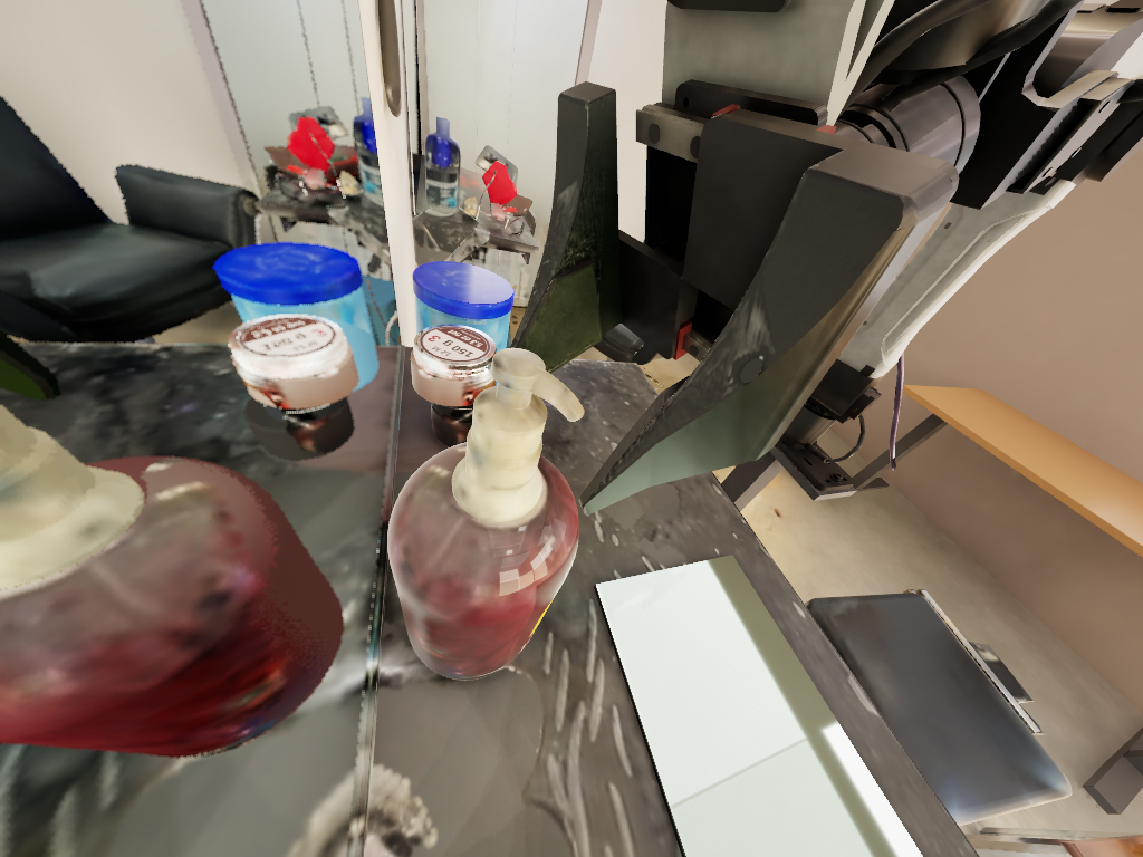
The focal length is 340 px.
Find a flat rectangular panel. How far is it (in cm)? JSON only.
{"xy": [698, 710], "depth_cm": 25.5}
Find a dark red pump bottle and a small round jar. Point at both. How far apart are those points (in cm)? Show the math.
Dark red pump bottle: pixel (487, 585), depth ≈ 14.4 cm
Small round jar: pixel (433, 384), depth ≈ 31.3 cm
Gap across the image ≈ 13.9 cm
Depth gap = 31.3 - 14.4 = 16.9 cm
Total distance = √(gap across the image² + depth gap²) = √(13.9² + 16.9²) = 21.9 cm
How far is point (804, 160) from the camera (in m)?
0.079
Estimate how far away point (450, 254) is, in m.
1.082
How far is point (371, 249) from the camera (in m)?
0.282
